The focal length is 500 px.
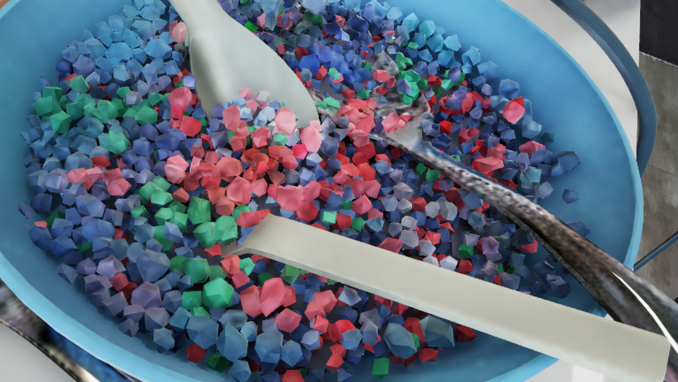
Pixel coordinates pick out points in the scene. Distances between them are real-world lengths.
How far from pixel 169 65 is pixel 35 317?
0.080 meters

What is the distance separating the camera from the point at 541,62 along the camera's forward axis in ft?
0.575

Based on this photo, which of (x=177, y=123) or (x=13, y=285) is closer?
(x=13, y=285)

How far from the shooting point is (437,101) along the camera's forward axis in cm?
18.4

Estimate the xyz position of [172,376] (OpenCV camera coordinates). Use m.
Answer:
(-0.027, 0.030, 0.080)

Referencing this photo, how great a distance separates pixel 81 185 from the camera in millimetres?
118

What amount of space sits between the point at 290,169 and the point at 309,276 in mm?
30

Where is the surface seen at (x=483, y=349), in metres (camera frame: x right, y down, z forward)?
(0.034, 0.037, 0.117)

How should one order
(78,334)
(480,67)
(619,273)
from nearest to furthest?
1. (78,334)
2. (619,273)
3. (480,67)

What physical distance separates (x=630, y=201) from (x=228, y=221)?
10.4 cm

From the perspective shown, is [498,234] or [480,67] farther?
[480,67]

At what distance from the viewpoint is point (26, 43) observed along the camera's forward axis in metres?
0.138

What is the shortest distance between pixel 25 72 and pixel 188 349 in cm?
9.0

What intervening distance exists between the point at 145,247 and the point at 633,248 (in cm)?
11.4

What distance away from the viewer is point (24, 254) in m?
0.101

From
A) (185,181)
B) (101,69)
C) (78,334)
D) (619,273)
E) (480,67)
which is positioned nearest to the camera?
(78,334)

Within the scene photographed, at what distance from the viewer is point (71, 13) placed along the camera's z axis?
15.2 cm

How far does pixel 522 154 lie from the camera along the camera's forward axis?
6.34 inches

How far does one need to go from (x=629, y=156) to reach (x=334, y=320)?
0.093 m

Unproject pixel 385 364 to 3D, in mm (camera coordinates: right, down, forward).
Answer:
(11, 39, 113)

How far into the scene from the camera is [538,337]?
3.39 inches

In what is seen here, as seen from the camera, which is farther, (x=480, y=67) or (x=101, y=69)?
(x=480, y=67)

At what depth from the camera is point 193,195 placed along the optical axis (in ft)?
0.434
